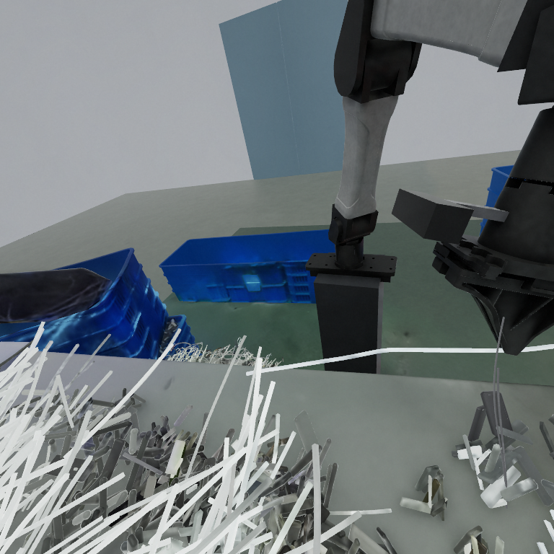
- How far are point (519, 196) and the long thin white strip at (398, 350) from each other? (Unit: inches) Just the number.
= 7
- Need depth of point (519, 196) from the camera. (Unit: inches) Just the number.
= 8
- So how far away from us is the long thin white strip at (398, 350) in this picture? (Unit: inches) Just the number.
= 12
